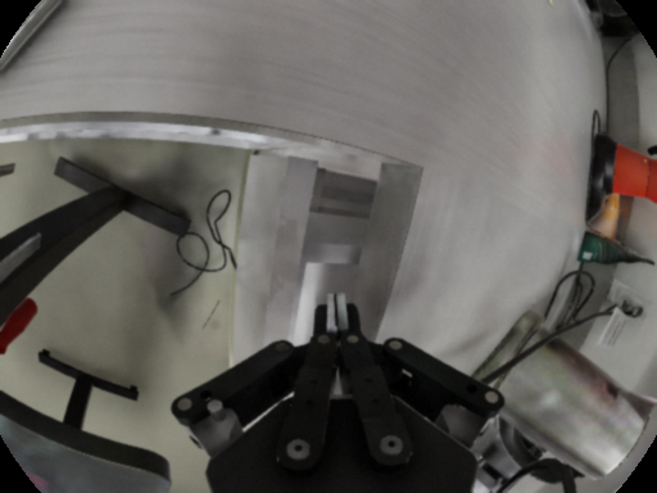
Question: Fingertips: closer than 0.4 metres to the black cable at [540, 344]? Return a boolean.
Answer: True

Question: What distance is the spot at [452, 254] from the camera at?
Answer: 0.160 metres.

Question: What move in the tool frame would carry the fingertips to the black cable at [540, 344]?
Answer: 0.235 metres right; 0.089 metres down; 0.024 metres forward.

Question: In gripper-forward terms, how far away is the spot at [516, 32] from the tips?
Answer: 0.044 metres.

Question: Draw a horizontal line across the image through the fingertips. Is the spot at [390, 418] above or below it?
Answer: Below.

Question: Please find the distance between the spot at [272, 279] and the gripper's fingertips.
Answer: 0.042 metres.

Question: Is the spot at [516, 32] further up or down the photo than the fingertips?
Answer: Up.

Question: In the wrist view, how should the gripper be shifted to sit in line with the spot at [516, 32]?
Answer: 0.152 metres right; 0.211 metres up.

